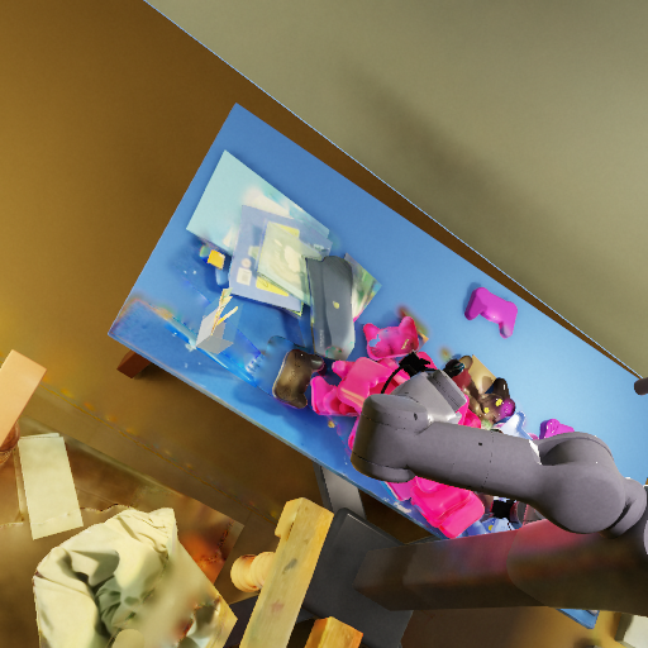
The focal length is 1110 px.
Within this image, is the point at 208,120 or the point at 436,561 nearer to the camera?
the point at 436,561

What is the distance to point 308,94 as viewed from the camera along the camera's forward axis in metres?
2.925

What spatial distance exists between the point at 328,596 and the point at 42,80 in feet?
4.741

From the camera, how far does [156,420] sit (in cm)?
266.5

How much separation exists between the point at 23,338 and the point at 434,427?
4.343 ft

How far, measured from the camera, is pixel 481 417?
2419mm

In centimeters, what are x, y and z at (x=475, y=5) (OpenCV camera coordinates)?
(32.5, -68.5, 237.9)

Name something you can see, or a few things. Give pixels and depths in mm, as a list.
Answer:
- light blue book [234,182]: 2352 mm
- pale green packet [292,274]: 2342 mm
- cream card strip [57,484]: 2256 mm
- dark grey case [325,284]: 2352 mm
- pink toy [367,377]: 2303 mm

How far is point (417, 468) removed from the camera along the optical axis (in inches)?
62.21

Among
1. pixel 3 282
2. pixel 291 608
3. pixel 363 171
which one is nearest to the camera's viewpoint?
pixel 291 608

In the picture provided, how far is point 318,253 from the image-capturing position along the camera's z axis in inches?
93.62

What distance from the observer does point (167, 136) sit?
9.387ft

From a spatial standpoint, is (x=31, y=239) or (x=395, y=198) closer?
(x=31, y=239)

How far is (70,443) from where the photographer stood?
2290 millimetres

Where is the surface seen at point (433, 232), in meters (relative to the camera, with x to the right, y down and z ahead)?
(0.308, -0.259, 3.116)

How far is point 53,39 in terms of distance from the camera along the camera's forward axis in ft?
9.188

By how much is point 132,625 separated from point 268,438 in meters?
0.701

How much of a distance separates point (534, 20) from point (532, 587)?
46.40 inches
